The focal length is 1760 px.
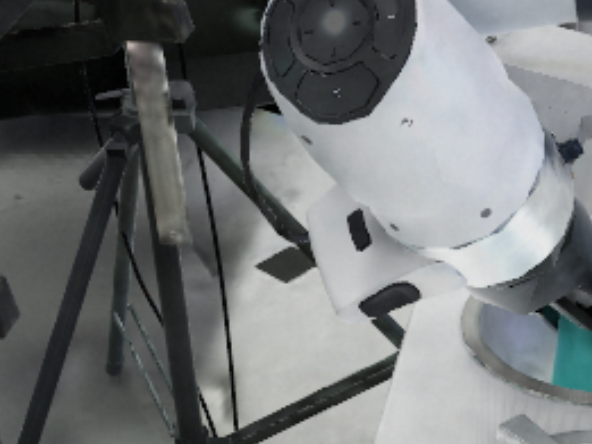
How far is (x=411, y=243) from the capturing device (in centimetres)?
79.7

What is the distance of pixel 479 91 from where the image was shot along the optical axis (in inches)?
28.57

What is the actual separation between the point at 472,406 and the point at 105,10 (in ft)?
0.925

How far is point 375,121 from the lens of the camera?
27.52 inches

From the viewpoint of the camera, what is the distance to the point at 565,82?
846mm

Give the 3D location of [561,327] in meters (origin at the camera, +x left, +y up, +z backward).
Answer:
(-0.149, -0.059, -0.980)

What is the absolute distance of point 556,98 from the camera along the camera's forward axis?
0.847m

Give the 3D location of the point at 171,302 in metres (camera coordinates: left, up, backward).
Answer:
(0.103, -0.067, -1.466)

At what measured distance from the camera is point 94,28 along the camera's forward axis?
93.3cm

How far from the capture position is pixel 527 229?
2.604 feet

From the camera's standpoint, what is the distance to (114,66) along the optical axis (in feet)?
7.091

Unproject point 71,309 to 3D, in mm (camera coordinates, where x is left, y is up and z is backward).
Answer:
(171, -67, -1357)

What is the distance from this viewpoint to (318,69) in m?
0.703
